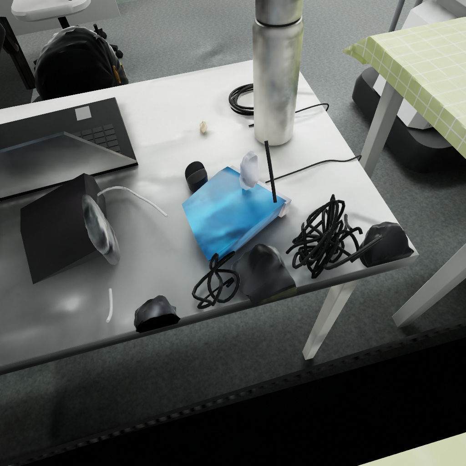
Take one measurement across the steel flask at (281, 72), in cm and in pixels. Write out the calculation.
Actual span ≈ 7.6 cm
Edges: (253, 72), (299, 72)
Span in pixels = 299 - 253 = 46 px
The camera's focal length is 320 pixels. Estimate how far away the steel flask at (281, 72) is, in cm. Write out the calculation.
Distance from the camera = focal length * actual span / span in pixels = 320 * 7.6 / 46 = 52.9 cm
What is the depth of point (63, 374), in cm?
114.2
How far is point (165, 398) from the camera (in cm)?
107.7
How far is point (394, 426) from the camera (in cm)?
99.3
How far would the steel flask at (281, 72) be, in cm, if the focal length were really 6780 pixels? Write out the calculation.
Distance from the camera = focal length * actual span / span in pixels = 6780 * 7.6 / 46 = 1120.2 cm
